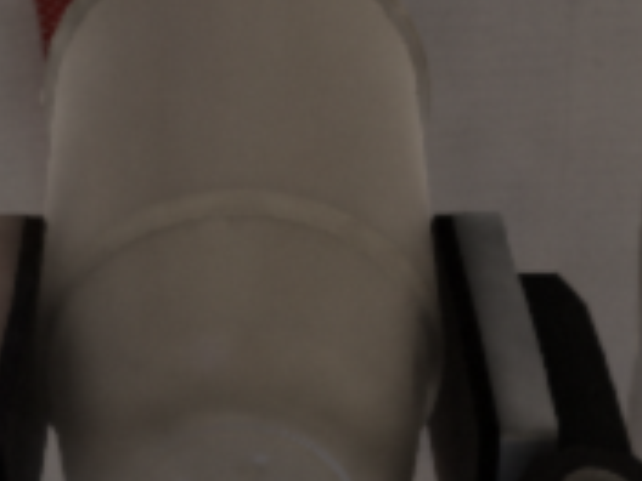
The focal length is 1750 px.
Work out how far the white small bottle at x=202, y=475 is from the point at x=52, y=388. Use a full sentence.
Measured in 3D, the distance from the white small bottle at x=202, y=475 to the point at x=52, y=388 is 0.8 inches.

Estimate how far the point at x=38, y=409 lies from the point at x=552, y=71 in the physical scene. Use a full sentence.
The real-world distance between the point at x=552, y=71 and the point at x=38, y=409 is approximately 4.6 inches.

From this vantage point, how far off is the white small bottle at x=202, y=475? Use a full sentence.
Measured from the camera, the white small bottle at x=202, y=475 is 5.6 inches away.

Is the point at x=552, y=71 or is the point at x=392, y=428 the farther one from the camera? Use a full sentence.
Checking the point at x=552, y=71 against the point at x=392, y=428, the farther from the camera turns out to be the point at x=552, y=71.

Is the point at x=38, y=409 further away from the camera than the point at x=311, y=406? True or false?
true

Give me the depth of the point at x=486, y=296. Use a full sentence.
The camera sees the point at x=486, y=296 at a depth of 6.2 inches.

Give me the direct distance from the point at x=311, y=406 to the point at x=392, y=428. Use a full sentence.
The point at x=392, y=428 lies at a distance from the point at x=311, y=406 of about 0.3 inches.

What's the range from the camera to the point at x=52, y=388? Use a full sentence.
Looking through the camera, the point at x=52, y=388 is about 6.1 inches away.

